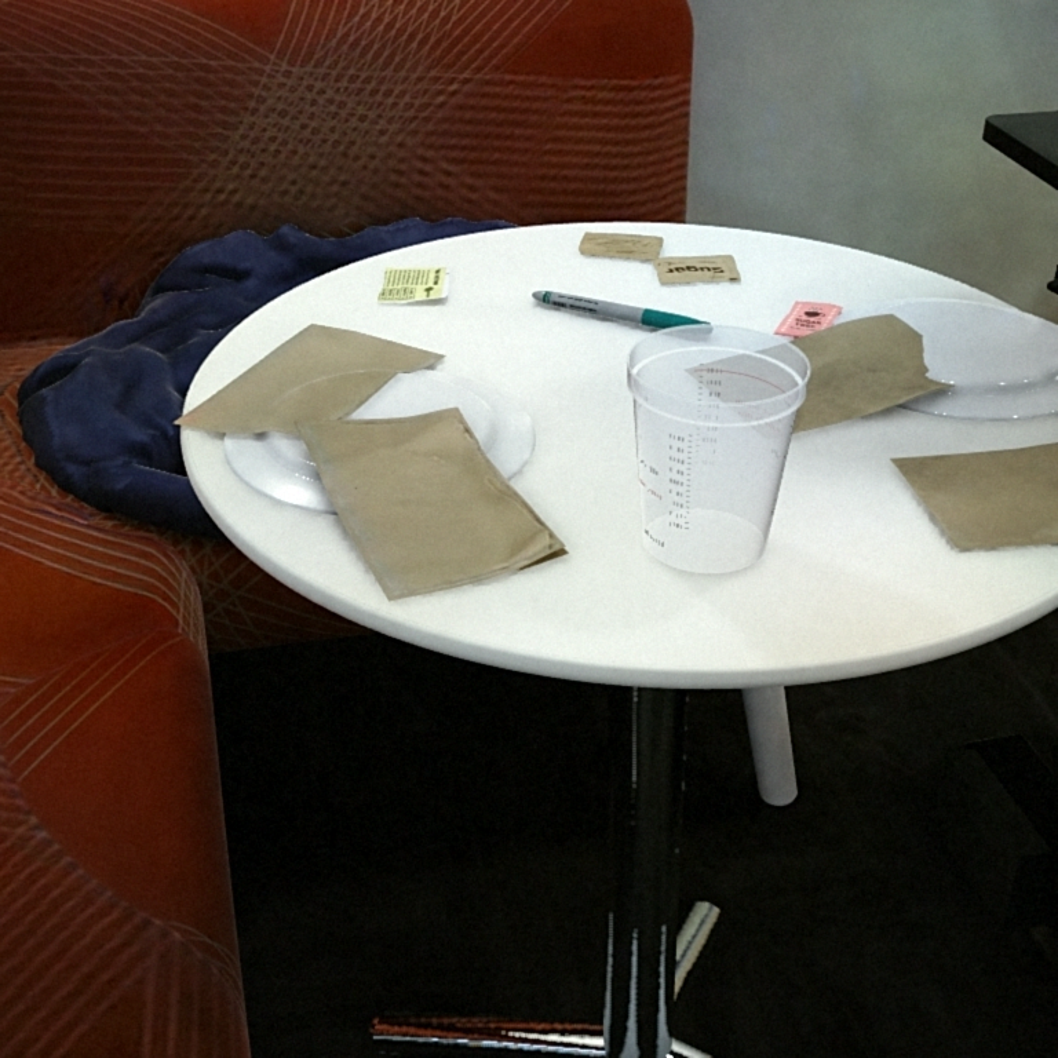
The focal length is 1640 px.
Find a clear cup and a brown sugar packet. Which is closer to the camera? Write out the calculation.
Clear cup: pixel (732, 389), depth: about 89.5 cm
Brown sugar packet: pixel (620, 244), depth: about 126.3 cm
Compare the depths: 89.5 < 126.3
Closer to the camera: clear cup
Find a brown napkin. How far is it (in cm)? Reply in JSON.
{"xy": [305, 382], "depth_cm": 104.7}
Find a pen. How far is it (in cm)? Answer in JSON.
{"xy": [582, 301], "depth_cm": 115.6}
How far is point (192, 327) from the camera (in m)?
1.688
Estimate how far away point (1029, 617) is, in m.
0.854
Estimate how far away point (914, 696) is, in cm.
196.5
